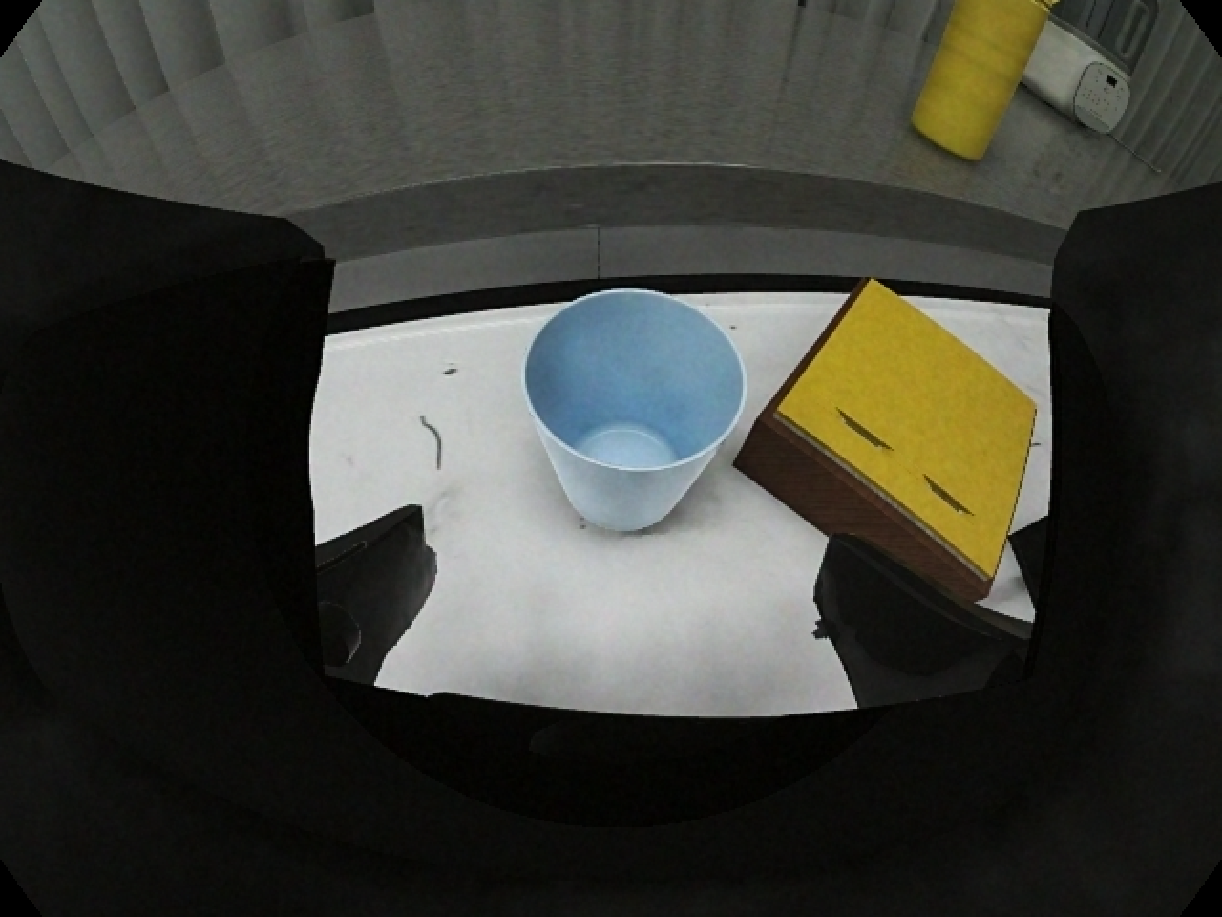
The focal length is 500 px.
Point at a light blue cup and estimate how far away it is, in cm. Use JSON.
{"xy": [627, 358], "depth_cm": 20.8}
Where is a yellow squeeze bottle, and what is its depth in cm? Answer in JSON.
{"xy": [969, 79], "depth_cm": 20.2}
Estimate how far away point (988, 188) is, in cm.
23.9
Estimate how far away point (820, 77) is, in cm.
30.3
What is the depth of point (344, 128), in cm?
23.6
